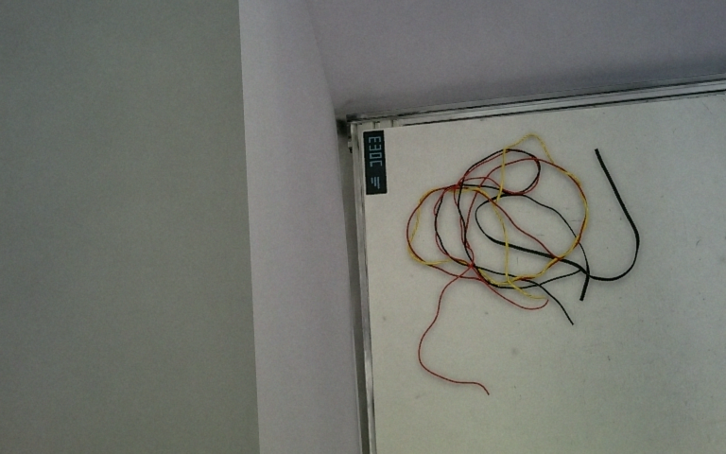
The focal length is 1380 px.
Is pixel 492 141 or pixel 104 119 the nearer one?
pixel 492 141

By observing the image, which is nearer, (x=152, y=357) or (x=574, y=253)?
(x=574, y=253)

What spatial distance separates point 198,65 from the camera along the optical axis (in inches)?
126.13

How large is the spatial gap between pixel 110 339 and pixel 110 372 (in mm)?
74

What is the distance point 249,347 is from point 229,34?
75.5cm

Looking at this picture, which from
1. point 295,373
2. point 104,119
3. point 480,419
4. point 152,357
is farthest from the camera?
point 104,119

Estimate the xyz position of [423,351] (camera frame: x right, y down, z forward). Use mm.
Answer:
(94, 191, 2122)

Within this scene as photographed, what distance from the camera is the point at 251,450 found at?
9.504ft

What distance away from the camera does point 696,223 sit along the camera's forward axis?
213.8 centimetres

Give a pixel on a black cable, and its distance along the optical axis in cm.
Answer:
(596, 152), 218.9 cm

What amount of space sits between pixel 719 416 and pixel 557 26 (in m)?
0.63

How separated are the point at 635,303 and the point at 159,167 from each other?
137.2cm

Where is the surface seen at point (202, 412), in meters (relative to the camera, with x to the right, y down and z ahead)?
(-0.341, 0.396, 2.935)

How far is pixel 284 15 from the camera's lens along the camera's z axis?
1642 mm

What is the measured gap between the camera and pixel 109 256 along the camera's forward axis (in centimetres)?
307.5

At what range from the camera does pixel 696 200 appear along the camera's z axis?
2.15 m

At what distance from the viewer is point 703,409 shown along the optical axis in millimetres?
2046

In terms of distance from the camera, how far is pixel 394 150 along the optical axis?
2.23 metres
